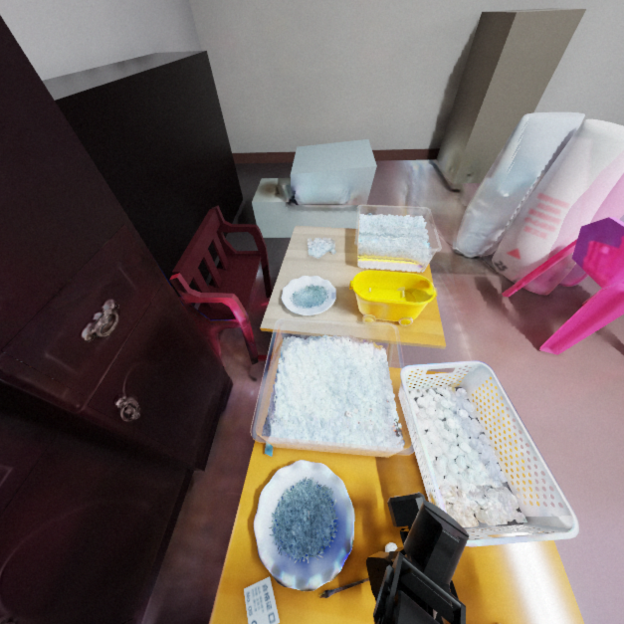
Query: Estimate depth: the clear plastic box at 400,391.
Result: about 539 millimetres
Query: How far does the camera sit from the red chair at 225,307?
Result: about 1058 millimetres
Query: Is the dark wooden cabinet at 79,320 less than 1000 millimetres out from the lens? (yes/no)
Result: yes
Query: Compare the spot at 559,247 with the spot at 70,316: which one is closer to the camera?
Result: the spot at 70,316
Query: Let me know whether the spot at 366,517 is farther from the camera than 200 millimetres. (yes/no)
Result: yes
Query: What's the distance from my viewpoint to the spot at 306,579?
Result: about 435 millimetres
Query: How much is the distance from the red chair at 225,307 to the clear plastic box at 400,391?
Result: about 779 millimetres
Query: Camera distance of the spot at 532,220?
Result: about 1411 millimetres
